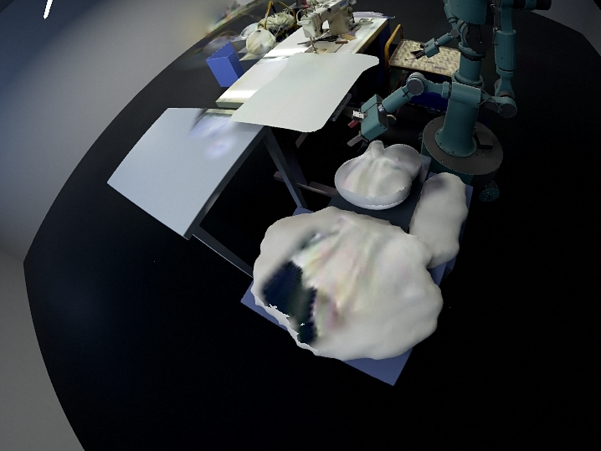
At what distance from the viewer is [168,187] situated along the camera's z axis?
0.957 m

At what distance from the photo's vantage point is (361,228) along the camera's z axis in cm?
91.0

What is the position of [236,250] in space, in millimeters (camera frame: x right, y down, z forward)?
(-402, 157, 1585)

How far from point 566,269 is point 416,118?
1.485 meters

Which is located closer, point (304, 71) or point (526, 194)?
point (304, 71)

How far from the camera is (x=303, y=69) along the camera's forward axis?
1050mm

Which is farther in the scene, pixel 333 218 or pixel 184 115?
pixel 184 115

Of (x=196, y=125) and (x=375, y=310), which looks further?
(x=196, y=125)

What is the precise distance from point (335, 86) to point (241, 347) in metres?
1.353

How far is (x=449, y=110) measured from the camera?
1036mm

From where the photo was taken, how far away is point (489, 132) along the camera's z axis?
117.8cm

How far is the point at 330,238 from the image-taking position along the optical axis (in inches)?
36.08

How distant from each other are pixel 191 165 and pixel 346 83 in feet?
2.334

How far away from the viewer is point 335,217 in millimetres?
971

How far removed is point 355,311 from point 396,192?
1.416 feet

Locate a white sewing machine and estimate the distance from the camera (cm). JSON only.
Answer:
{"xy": [336, 14], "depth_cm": 107.7}

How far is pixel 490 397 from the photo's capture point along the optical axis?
81.0 cm

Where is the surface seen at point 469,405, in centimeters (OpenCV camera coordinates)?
(80.8, 84.9, 83.2)
